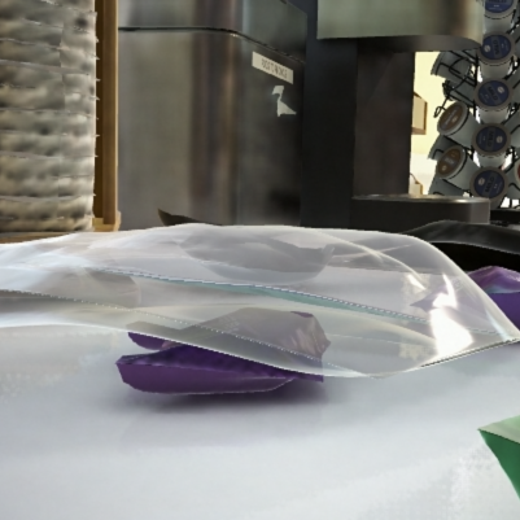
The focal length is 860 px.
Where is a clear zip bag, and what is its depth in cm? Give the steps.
Location: (293, 287)
Opposite edges: (221, 225), (221, 392)
Apparent size = 392 − 225 = 167 px
Actual size ≈ 4.6 cm
Distance = focal length × actual size / apparent size = 860 × 4.6 / 167 = 23.7 cm
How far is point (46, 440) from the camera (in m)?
0.20
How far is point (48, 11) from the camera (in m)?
0.37
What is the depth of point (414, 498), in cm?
17.1
